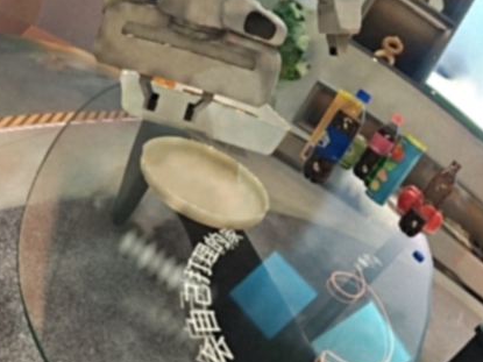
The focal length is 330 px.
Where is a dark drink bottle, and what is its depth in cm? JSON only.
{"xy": [339, 144], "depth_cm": 63.4}
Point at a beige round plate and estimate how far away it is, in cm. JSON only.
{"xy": [192, 189], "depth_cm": 42.9}
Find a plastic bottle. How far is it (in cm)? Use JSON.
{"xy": [431, 206], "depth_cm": 69.2}
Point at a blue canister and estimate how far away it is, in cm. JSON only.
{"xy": [410, 150], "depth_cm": 74.9}
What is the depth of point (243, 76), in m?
0.318
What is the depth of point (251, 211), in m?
0.458
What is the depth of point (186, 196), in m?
0.408
